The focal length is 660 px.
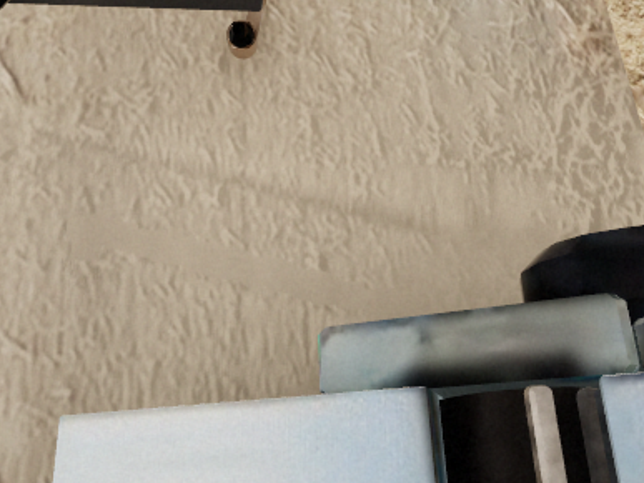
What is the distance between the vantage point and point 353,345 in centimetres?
15.0

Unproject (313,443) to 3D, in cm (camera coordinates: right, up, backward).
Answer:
(-0.2, -4.1, -13.6)

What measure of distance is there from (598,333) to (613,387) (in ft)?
0.05

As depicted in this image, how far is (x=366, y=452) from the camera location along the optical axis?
13.2cm

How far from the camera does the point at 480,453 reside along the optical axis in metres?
0.13

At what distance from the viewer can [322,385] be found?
0.15 meters

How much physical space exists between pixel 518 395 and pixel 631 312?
0.03 m

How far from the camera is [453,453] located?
0.13 meters

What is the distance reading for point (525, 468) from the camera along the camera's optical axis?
0.12 metres

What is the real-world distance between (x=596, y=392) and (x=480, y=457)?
0.03m

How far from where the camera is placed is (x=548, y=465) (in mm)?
119

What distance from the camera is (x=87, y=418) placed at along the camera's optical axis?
6.18 inches

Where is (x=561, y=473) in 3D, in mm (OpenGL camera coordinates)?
(42, -41, -119)

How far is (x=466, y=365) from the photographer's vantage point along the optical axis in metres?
0.14

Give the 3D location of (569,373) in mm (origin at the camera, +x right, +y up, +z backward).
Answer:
(49, -26, -134)
